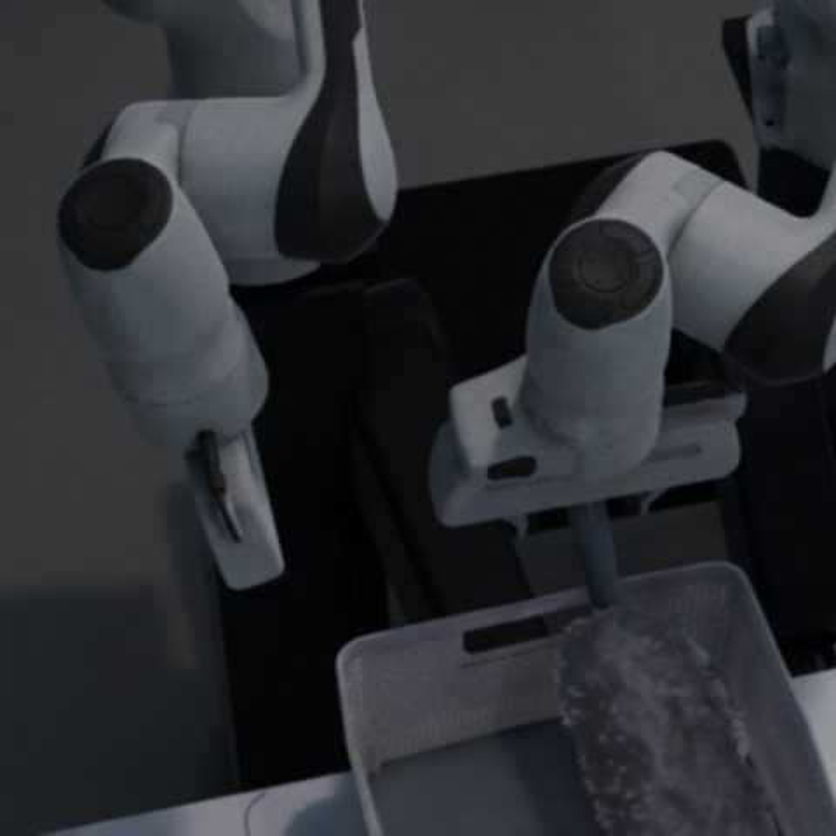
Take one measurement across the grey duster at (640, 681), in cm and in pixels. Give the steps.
True size: about 10.5 cm
Endpoints: (559, 710), (711, 656)
Size in pixels = sqrt((711 - 559)^2 + (710 - 656)^2) = 161 px
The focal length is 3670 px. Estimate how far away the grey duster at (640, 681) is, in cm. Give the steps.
Depth = focal length * true size / size in pixels = 3670 * 10.5 / 161 = 239.3 cm
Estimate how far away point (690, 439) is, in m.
2.345
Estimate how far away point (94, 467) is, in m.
3.657
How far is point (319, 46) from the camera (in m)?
2.167
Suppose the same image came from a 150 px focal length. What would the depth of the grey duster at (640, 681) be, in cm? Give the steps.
Depth = focal length * true size / size in pixels = 150 * 10.5 / 161 = 9.8 cm
